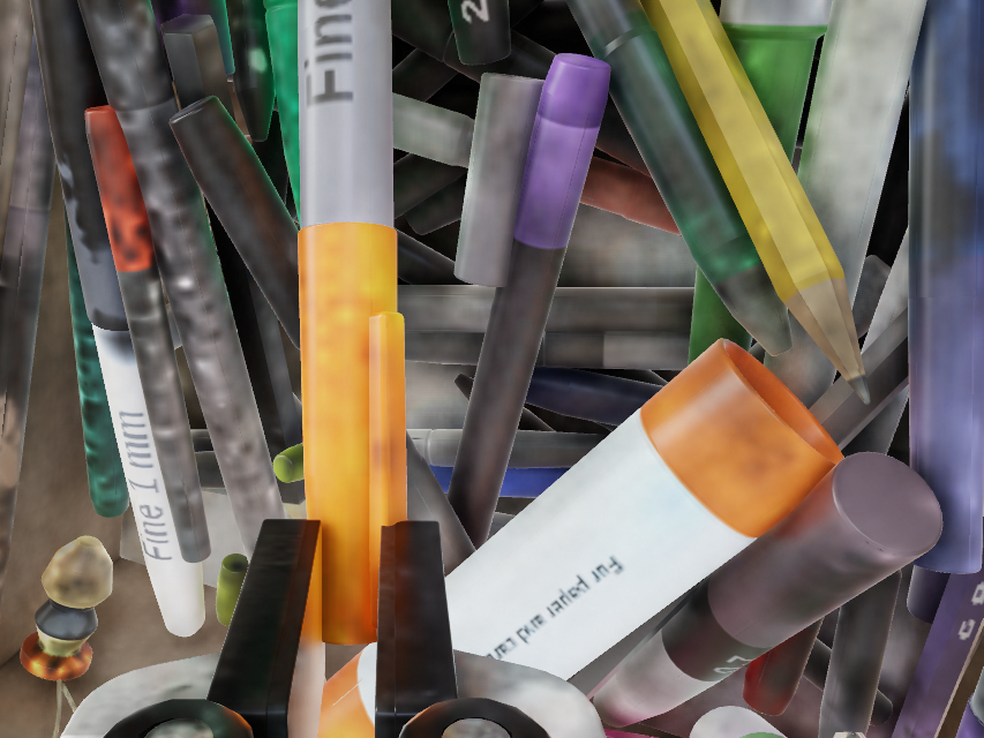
Give the along-axis distance from the fingertip plane to the glue stick. Answer: 0.014 meters.
how far till the fingertips are even with the yellow pencil near column 738, row 113 Answer: 0.018 meters.
What's the lateral misalignment of the yellow pencil near column 738, row 113 relative to the jaws? Answer: Right 0.048 meters.
How much more must the gripper move forward for its fingers to be level with the dark pen near column 252, row 221? Answer: 0.024 meters.
